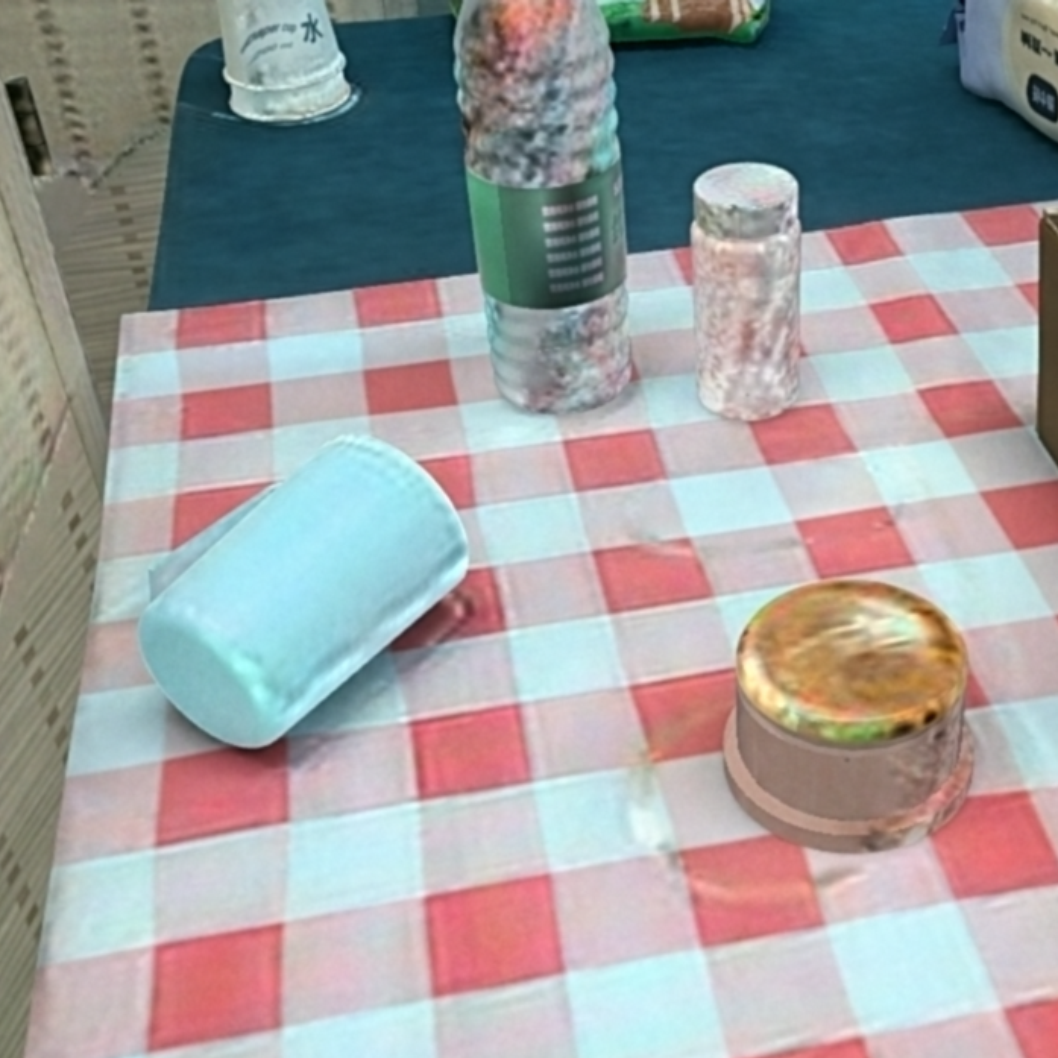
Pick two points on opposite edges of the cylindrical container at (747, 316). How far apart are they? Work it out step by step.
Real size ~ 4.6 cm
Opposite edges: (694, 320), (799, 319)
Size in pixels = sqrt((799 - 694)**2 + (320 - 319)**2) = 105 px
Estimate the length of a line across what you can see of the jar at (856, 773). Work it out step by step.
Real size ~ 8.1 cm
Opposite edges: (724, 767), (971, 780)
Size in pixels = sqrt((971 - 724)**2 + (780 - 767)**2) = 247 px
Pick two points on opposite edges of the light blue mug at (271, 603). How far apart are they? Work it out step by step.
Real size ~ 11.8 cm
Opposite edges: (165, 694), (424, 472)
Size in pixels = sqrt((424 - 165)**2 + (694 - 472)**2) = 341 px
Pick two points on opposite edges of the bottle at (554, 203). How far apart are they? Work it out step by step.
Real size ~ 6.4 cm
Opposite edges: (470, 211), (623, 197)
Size in pixels = sqrt((623 - 470)**2 + (211 - 197)**2) = 154 px
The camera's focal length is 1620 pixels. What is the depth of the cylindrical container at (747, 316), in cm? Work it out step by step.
Distance = focal length * real size / size in pixels = 1620 * 4.6 / 105 = 71.0 cm
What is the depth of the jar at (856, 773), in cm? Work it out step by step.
Distance = focal length * real size / size in pixels = 1620 * 8.1 / 247 = 53.1 cm
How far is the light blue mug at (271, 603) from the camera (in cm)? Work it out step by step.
Distance = focal length * real size / size in pixels = 1620 * 11.8 / 341 = 56.1 cm
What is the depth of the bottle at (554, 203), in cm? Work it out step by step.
Distance = focal length * real size / size in pixels = 1620 * 6.4 / 154 = 67.3 cm
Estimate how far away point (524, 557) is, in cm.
64.8
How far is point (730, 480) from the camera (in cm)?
68.4
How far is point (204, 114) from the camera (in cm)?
100.8
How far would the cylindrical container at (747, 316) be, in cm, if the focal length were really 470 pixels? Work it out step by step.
Distance = focal length * real size / size in pixels = 470 * 4.6 / 105 = 20.6 cm
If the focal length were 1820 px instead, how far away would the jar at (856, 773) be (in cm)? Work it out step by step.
Distance = focal length * real size / size in pixels = 1820 * 8.1 / 247 = 59.7 cm
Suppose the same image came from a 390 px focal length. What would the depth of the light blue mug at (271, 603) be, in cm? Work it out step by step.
Distance = focal length * real size / size in pixels = 390 * 11.8 / 341 = 13.5 cm
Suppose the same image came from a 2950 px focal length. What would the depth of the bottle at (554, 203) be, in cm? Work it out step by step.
Distance = focal length * real size / size in pixels = 2950 * 6.4 / 154 = 122.6 cm
